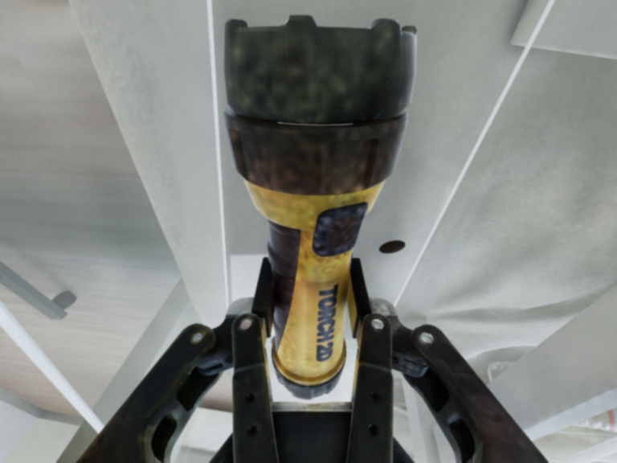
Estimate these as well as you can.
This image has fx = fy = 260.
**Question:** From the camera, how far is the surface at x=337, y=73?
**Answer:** The surface at x=337, y=73 is at a depth of 6.7 centimetres.

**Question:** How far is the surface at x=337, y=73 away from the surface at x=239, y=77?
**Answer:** The surface at x=239, y=77 lies at a distance from the surface at x=337, y=73 of about 2.6 centimetres.

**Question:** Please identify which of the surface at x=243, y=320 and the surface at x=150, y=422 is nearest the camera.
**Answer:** Checking the surface at x=243, y=320 against the surface at x=150, y=422, the one with less depth is the surface at x=150, y=422.

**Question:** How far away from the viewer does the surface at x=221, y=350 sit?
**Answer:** Relative to the camera, the surface at x=221, y=350 sits at a depth of 10.6 centimetres.

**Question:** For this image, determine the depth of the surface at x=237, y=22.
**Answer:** The range from the camera to the surface at x=237, y=22 is 6.9 centimetres.

